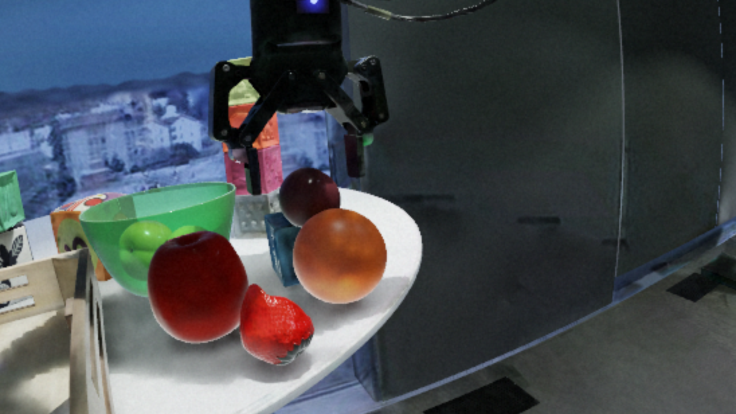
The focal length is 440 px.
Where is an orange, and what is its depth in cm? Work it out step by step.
Location: (348, 243)
Edges: (339, 208), (339, 303)
Size in pixels = 303 - 208 = 95 px
Actual size ≈ 7.0 cm
Distance from the camera = focal length · actual size / size in pixels = 440 · 7.0 / 95 = 32.4 cm
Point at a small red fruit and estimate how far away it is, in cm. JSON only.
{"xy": [280, 329], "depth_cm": 23.3}
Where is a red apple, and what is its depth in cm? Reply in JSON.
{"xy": [196, 265], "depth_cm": 26.0}
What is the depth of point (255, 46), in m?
0.307
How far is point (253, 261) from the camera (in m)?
0.439
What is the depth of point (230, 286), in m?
0.273
